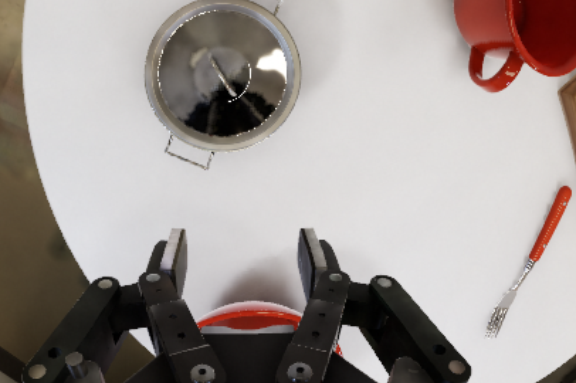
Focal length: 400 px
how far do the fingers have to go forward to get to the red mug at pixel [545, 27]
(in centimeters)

Around 8.9 centimeters.

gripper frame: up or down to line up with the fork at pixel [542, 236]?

Down.

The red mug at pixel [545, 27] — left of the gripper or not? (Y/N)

N.

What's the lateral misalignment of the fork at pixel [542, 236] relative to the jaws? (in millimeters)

319 millimeters to the right.

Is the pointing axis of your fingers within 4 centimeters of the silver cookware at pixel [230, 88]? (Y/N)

N.

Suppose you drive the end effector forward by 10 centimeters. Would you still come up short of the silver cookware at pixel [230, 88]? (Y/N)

N.

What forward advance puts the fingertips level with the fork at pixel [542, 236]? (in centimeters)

Around 10.9 centimeters.

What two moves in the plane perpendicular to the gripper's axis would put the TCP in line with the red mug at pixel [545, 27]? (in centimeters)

24.4 centimeters to the right and 12.3 centimeters up.

